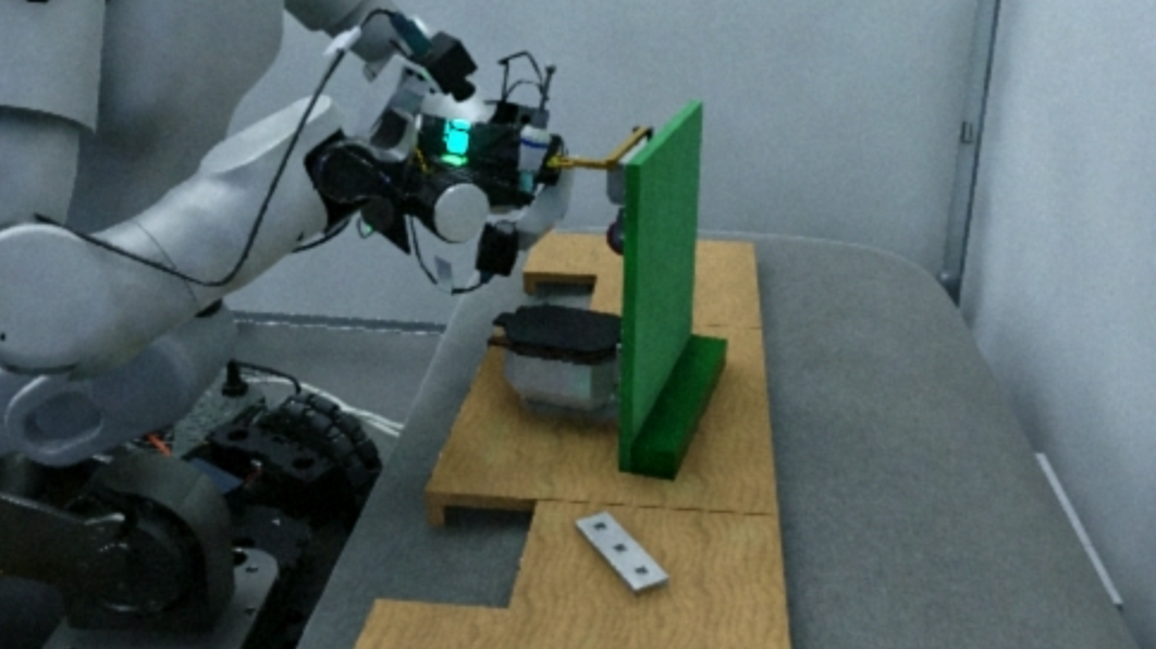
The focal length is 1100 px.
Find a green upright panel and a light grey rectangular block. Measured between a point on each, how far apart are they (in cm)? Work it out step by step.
Green upright panel: pixel (658, 361), depth ≈ 83.5 cm
Light grey rectangular block: pixel (607, 542), depth ≈ 70.1 cm
Difference across the image ≈ 10.7 cm
Depth difference = 83.5 - 70.1 = 13.4 cm
Distance = √(difference across the image² + depth difference²) = √(10.7² + 13.4²) = 17.1 cm
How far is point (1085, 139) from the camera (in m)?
1.15
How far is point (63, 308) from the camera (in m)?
0.58
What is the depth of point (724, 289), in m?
1.11
